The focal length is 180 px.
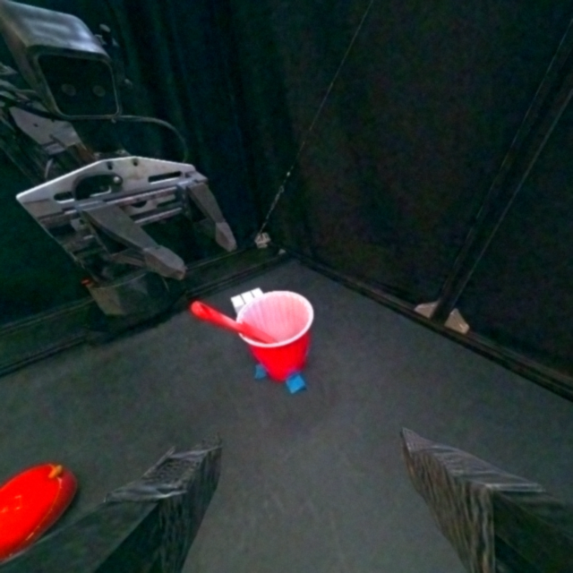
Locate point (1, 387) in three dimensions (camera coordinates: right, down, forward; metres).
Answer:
(-0.486, 0.172, 0.313)

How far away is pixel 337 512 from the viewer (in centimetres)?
17.1

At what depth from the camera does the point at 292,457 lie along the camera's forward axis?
0.206 m

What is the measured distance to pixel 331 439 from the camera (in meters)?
0.216

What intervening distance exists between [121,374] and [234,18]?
0.800 meters

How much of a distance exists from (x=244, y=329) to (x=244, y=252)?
0.537 meters

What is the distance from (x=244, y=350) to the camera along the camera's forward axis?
330mm

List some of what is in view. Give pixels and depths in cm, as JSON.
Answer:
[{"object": "red plastic cup", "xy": [286, 312], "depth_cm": 29.2}, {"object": "red toy apple", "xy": [37, 490], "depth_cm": 16.6}]

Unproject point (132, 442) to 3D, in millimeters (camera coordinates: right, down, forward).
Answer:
(-193, 196, 231)

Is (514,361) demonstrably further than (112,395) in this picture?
No

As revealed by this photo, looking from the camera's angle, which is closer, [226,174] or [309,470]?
[309,470]

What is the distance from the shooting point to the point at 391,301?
0.373m

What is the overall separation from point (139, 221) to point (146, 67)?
0.477m

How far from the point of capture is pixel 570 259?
0.199 meters

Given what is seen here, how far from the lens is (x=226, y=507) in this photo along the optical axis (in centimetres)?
18.0

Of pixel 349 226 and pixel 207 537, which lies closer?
pixel 207 537

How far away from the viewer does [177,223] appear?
21.85 inches

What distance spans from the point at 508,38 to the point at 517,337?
341 millimetres
